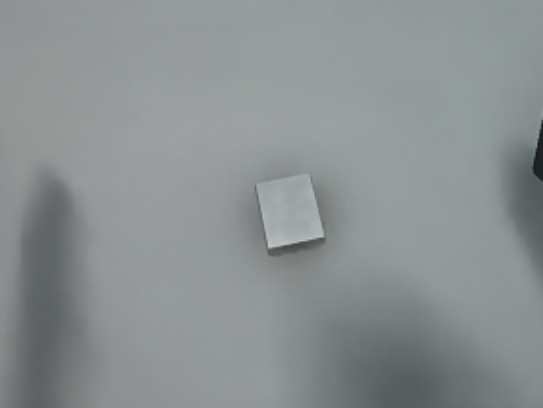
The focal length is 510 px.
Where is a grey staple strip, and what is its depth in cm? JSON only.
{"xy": [298, 221], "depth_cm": 10.3}
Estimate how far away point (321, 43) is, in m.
0.127
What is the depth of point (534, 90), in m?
0.121
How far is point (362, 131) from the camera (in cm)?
11.7
